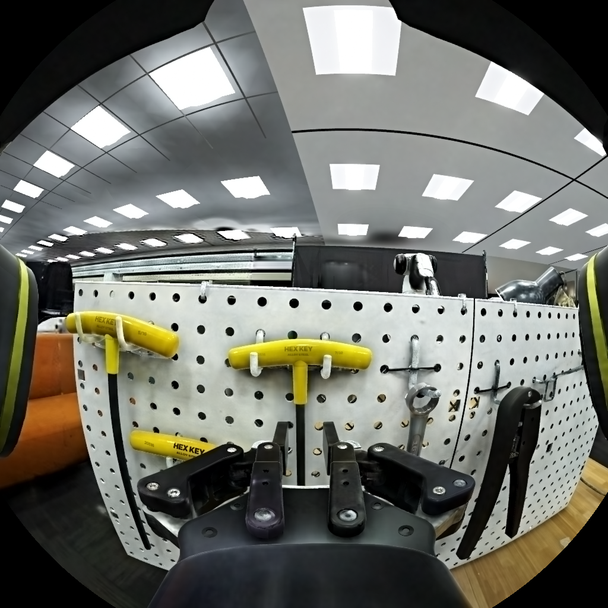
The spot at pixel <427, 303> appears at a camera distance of 191 mm.
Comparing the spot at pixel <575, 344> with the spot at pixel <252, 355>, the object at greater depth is the spot at pixel <575, 344>.
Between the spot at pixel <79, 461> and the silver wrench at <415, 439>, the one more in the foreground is the silver wrench at <415, 439>.
